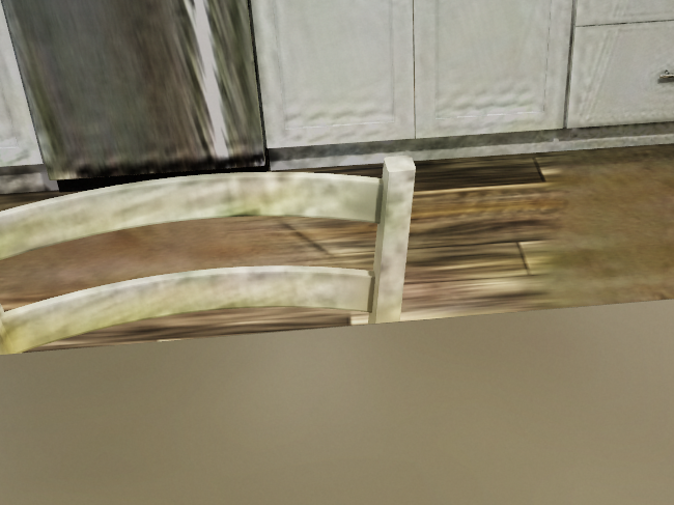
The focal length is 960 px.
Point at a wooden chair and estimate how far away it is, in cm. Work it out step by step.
Pixel: (309, 192)
Opposite edges: (164, 178), (177, 313)
Size in pixels = √((177 − 164)² + (313 − 178)²) = 136 px
Actual size ≈ 14.2 cm
Depth = focal length × actual size ÷ size in pixels = 960 × 14.2 ÷ 136 = 100.2 cm
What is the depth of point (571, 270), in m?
2.399
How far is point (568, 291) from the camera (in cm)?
232.4
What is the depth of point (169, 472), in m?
0.641
